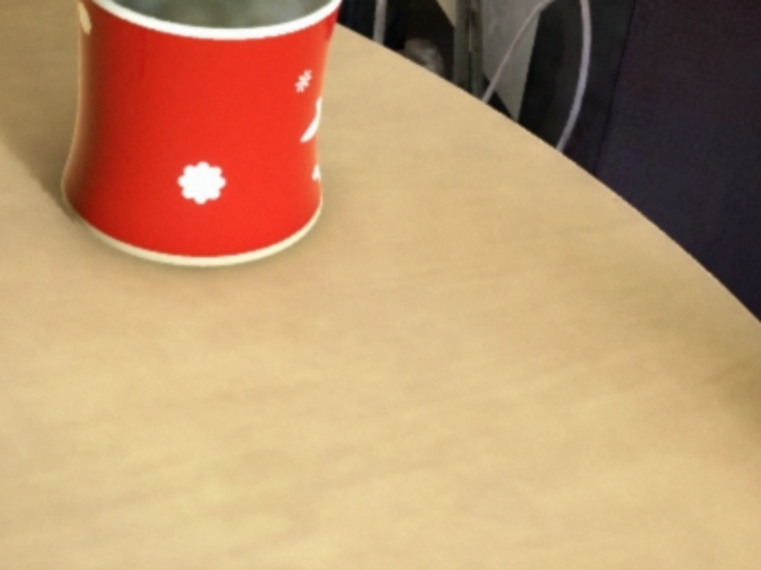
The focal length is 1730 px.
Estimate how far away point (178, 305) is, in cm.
57.8
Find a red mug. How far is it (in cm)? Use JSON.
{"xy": [208, 6], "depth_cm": 63.8}
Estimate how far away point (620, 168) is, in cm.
162.5
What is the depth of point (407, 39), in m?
2.316
